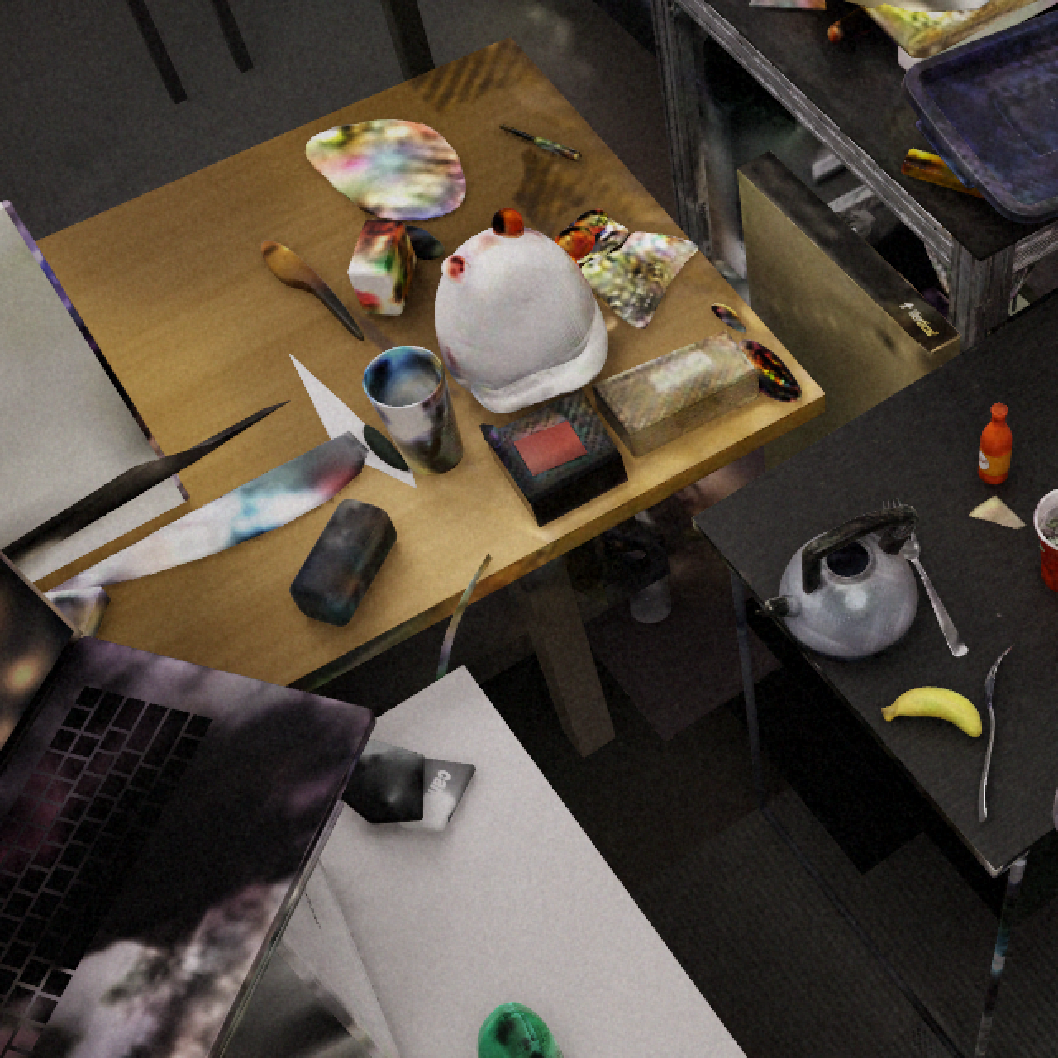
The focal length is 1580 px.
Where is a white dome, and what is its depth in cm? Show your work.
Pixel: (524, 314)
Opposite edges: (520, 409), (522, 221)
Size in the image = √((522 − 520)² + (409 − 221)²) = 188 px
Real size ≈ 19.8 cm
Depth = focal length × real size / size in the image = 1580 × 19.8 / 188 = 166.4 cm
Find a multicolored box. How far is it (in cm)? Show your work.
Pixel: (381, 257)
Opposite edges: (368, 313), (397, 220)
Size in the image = √((397 − 368)² + (313 − 220)²) = 97 px
Real size ≈ 11.4 cm
Depth = focal length × real size / size in the image = 1580 × 11.4 / 97 = 185.7 cm
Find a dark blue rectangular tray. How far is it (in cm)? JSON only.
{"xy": [1032, 103], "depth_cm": 183.4}
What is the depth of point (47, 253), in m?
1.953
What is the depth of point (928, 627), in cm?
159.8
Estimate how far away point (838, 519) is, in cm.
167.9
